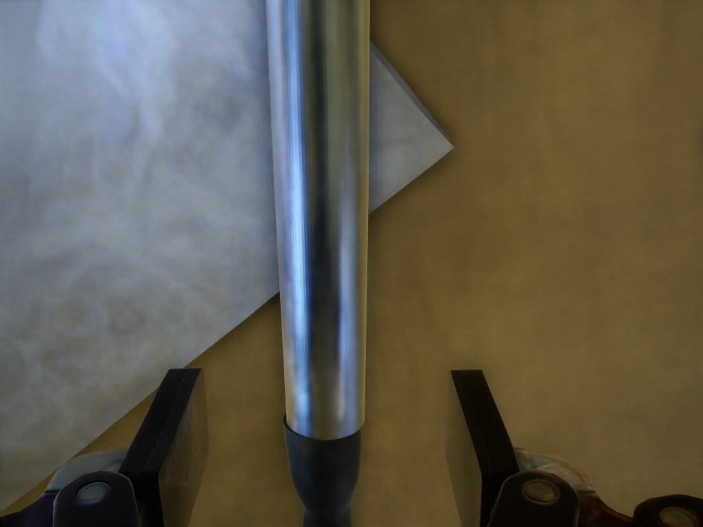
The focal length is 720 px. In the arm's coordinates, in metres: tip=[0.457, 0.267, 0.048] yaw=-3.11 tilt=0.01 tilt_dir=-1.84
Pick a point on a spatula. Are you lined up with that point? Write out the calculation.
Spatula: pixel (338, 135)
Spot straight below the gripper: (328, 391)
Offset right in the picture ≈ 0.002 m
Offset up in the picture ≈ 0.057 m
Picture right, in the arm's axes = (cos(yaw), sin(yaw)) = (cos(-3.11), sin(-3.11)) = (-1.000, -0.032)
Picture up, in the arm's axes = (-sin(yaw), cos(yaw)) = (0.032, -1.000)
Move = offset right * picture right + offset up * picture up = 0.002 * (-1.000, -0.032) + 0.057 * (0.032, -1.000) = (0.000, -0.057) m
New position = tip + move = (0.457, 0.267) + (0.000, -0.057) = (0.457, 0.210) m
Length of the move = sqrt(0.000^2 + (-0.057)^2) = 0.057 m
Lined up (within 0.02 m)? 0.057 >= 0.02, so no
